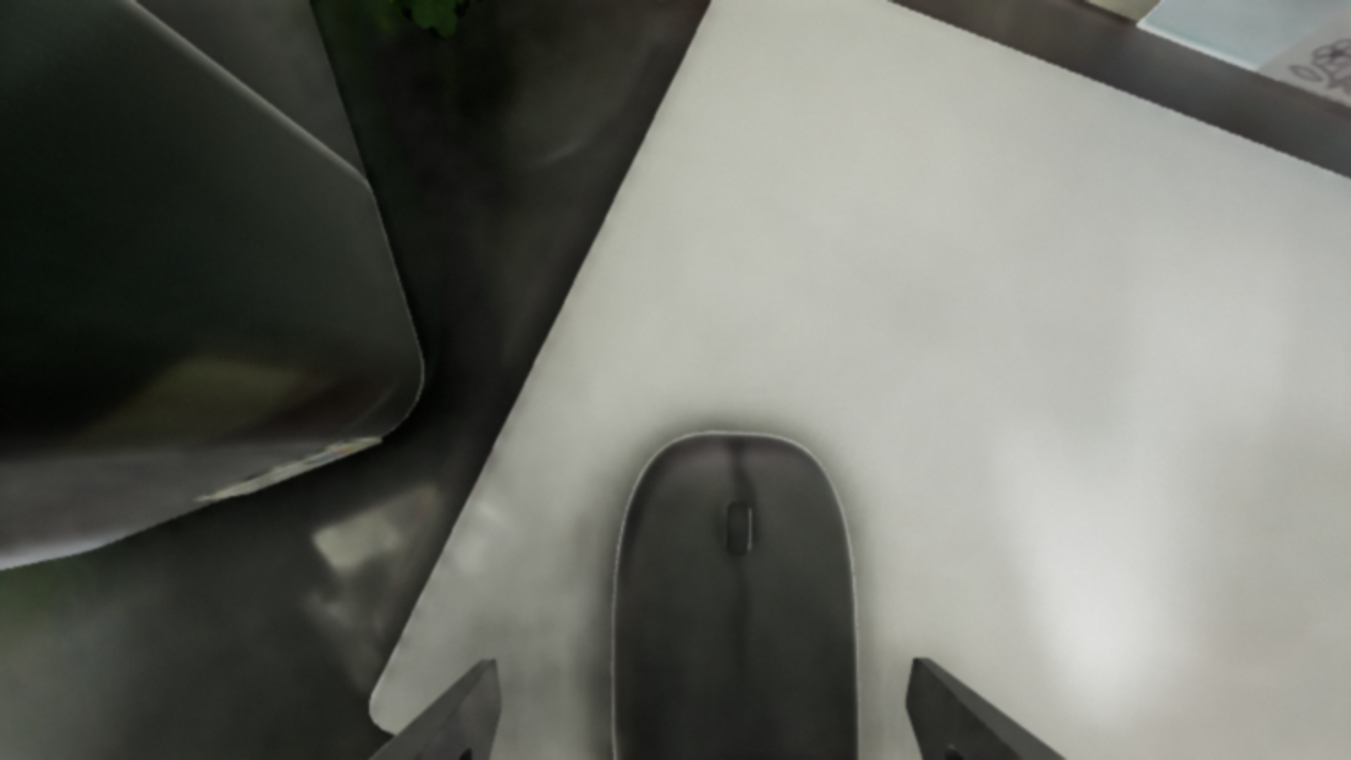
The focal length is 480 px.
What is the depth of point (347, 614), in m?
0.151
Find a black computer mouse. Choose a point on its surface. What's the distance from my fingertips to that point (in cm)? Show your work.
Where the fingertips would meet: at (704, 679), depth ≈ 10.3 cm
Black computer mouse: at (776, 635), depth ≈ 10.3 cm
Ahead = object depth - fingertip depth = 10.3 - 10.3 = 0.0 cm
Right of the fingertips ≈ 1.6 cm
Down from the fingertips ≈ -0.9 cm
Straight-line distance = √(ahead² + right² + down²) = √(0.0² + 1.6² + (-0.9)²) = 1.8 cm
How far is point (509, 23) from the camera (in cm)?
16.8
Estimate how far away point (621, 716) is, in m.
0.105
